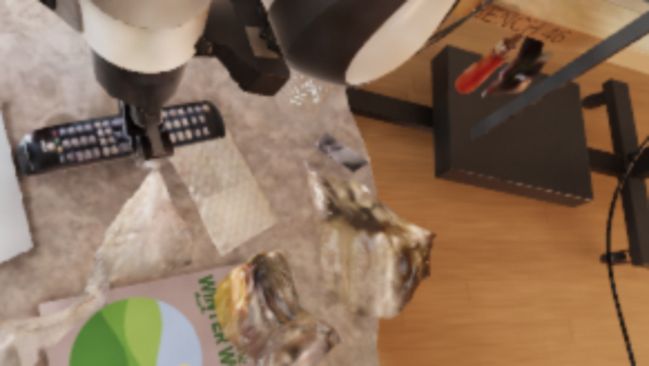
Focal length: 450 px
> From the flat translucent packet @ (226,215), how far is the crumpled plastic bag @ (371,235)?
16.8 centimetres
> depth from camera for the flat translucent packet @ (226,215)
49.2 centimetres
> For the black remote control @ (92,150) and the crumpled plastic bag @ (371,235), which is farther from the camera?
the crumpled plastic bag
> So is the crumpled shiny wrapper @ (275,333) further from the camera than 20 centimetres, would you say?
yes
